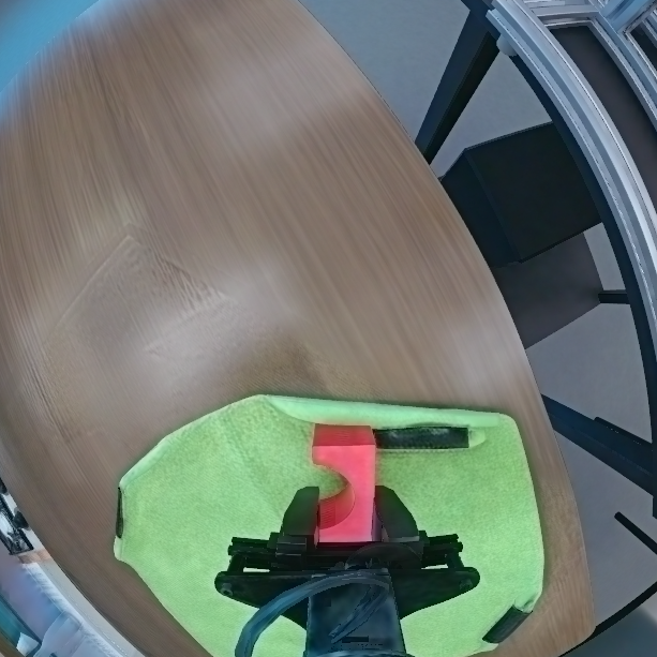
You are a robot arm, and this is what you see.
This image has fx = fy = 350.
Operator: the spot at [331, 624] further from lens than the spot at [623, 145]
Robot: No
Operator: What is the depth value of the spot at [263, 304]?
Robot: Looks like 17.7 cm.
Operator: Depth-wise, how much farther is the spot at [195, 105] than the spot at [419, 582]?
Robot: Roughly 6.9 cm.
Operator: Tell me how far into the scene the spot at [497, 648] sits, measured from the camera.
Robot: It's 19.1 cm away.
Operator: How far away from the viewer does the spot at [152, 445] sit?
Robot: Maybe 18.7 cm.
